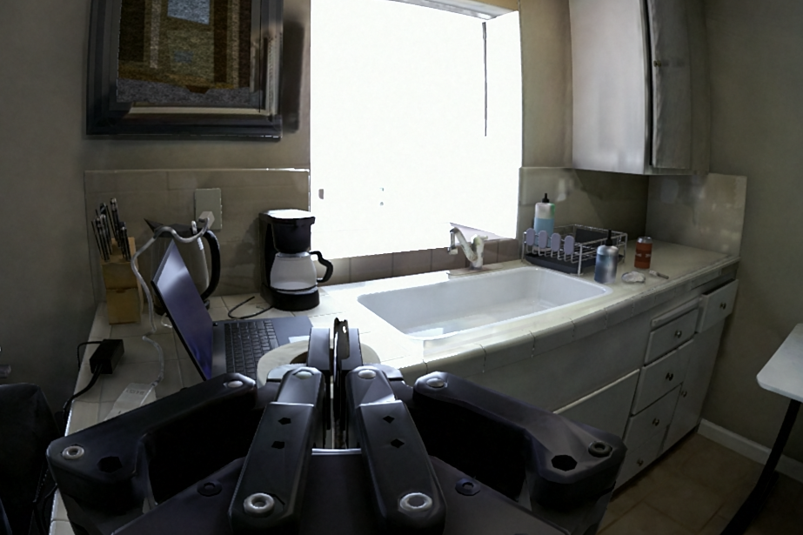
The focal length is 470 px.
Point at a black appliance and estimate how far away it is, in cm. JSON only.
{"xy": [291, 240], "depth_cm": 119.3}
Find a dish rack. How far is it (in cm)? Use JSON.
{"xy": [562, 260], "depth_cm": 165.3}
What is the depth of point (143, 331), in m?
1.042
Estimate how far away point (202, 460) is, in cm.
11.3
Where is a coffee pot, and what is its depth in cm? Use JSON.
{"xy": [293, 272], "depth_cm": 119.1}
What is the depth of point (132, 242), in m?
1.092
